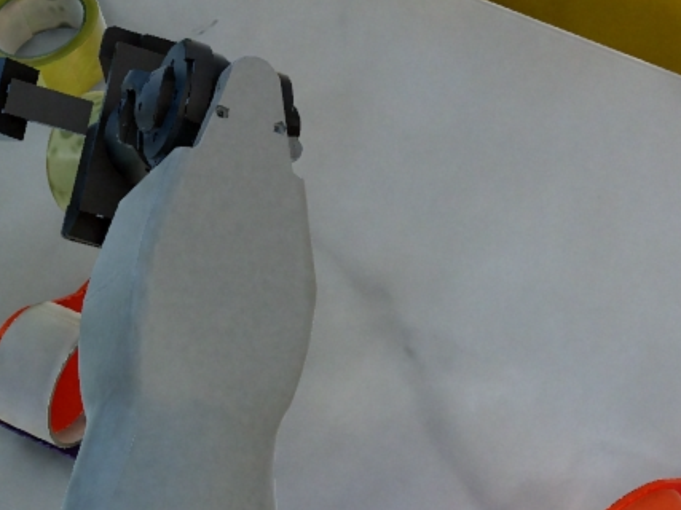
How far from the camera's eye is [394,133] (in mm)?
1103

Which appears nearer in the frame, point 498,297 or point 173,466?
point 173,466

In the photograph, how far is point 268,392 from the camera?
2.148 feet

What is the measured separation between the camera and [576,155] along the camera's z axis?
1.067 metres

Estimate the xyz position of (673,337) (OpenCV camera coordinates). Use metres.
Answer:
(0.223, 0.055, 0.966)

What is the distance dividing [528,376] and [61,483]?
32.1 centimetres

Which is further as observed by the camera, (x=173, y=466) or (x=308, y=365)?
(x=308, y=365)

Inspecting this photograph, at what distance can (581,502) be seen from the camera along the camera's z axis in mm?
905

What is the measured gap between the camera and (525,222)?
1037 mm

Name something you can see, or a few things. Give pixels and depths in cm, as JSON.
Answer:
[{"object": "white tape roll", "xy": [21, 389], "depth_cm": 91.5}]

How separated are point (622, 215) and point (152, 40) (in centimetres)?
37.0

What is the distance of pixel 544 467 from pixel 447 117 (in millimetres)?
307

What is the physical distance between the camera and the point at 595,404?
944 mm

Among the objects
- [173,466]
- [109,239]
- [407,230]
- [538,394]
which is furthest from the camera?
[407,230]

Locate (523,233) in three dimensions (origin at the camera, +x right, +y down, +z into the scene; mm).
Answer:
(131, -15, 1032)

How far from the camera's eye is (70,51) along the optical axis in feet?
3.722

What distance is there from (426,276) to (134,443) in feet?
1.401

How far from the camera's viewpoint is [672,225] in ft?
3.343
